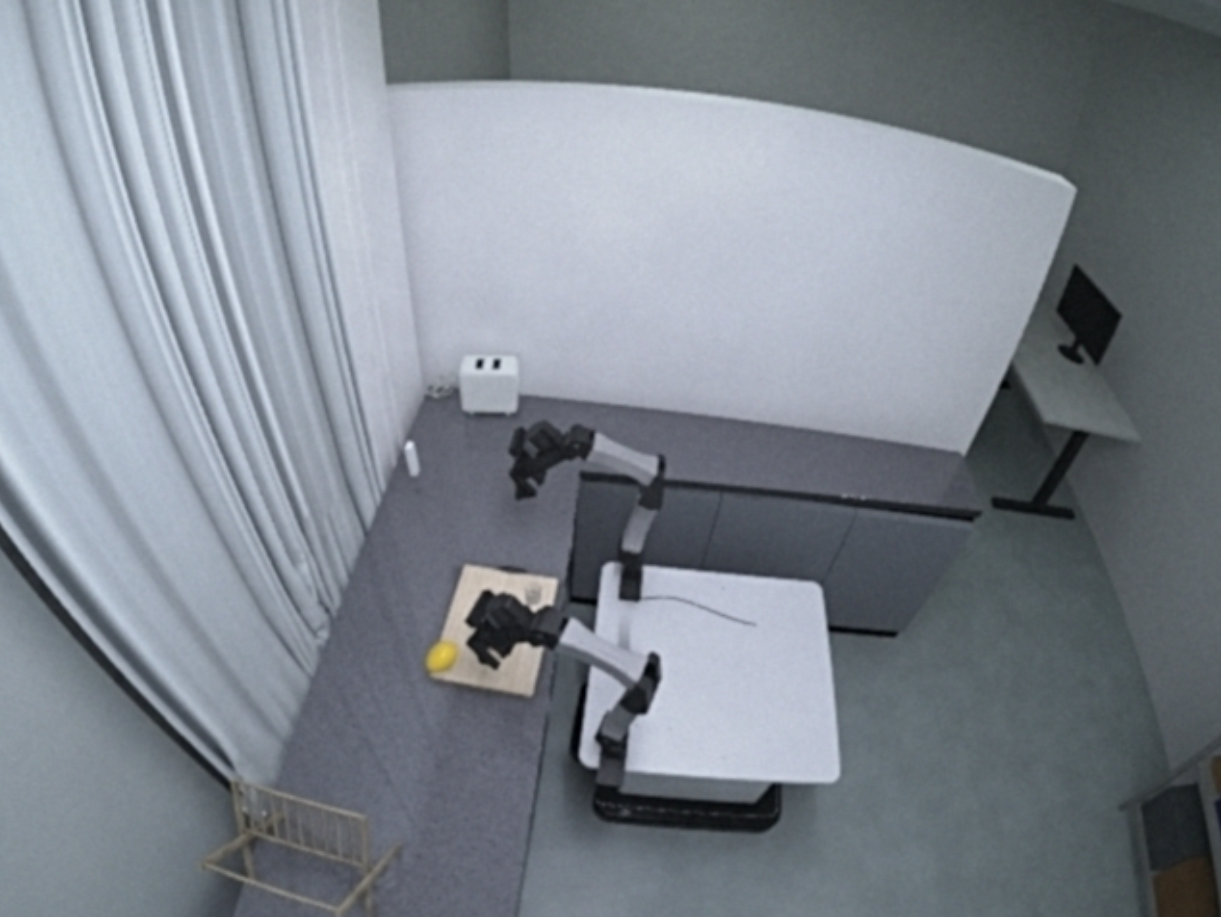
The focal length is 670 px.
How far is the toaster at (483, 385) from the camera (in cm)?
239.8
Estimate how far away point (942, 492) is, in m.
2.138
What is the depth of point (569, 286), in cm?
216.9
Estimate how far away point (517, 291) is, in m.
2.221
